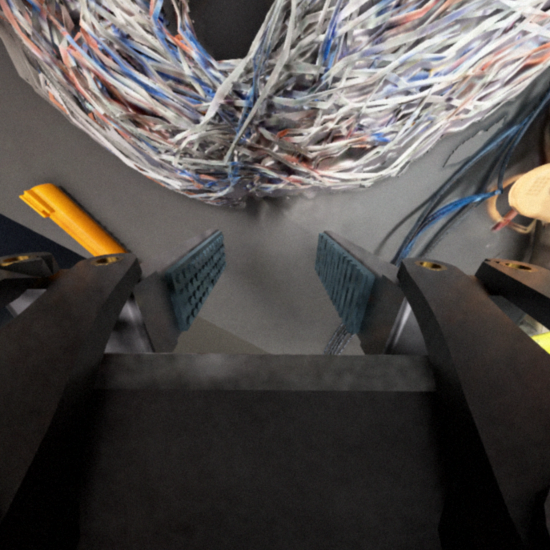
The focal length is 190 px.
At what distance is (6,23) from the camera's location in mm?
105

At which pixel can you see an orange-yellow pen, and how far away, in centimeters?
(52,206), 15.3 centimeters

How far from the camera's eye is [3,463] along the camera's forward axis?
0.010 m

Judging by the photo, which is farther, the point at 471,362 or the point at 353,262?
the point at 353,262

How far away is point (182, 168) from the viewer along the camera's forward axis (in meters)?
0.126

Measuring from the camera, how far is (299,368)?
0.023 metres

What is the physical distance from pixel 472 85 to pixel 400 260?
0.122 metres

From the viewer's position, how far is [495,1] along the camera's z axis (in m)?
0.081

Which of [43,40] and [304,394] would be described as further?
[43,40]

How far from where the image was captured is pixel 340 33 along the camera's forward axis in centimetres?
8.4

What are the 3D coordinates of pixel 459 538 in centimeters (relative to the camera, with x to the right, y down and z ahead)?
(1.5, 2.2, 1.4)

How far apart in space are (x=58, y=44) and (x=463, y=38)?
0.178 m

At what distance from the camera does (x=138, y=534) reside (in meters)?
0.010

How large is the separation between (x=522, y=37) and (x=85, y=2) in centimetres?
19.8

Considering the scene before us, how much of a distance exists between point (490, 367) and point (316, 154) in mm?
122

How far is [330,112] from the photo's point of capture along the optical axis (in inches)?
4.08

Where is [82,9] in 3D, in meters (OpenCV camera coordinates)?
(-0.082, -0.111, 0.087)
